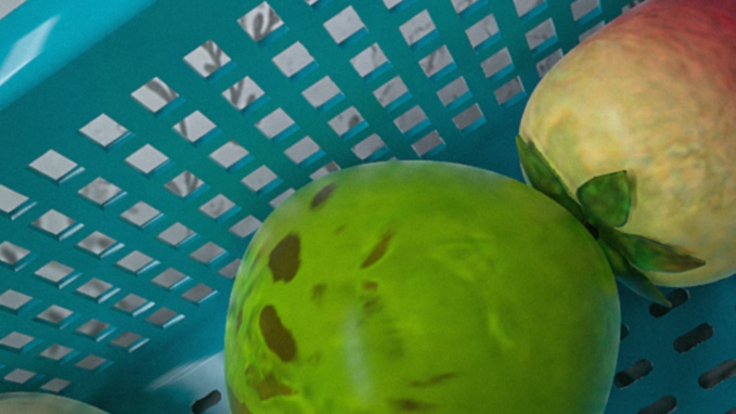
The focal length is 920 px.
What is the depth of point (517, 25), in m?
0.181
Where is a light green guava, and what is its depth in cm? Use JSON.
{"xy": [425, 266], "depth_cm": 14.7}
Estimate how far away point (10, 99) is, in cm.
13.5
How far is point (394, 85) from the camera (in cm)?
23.1
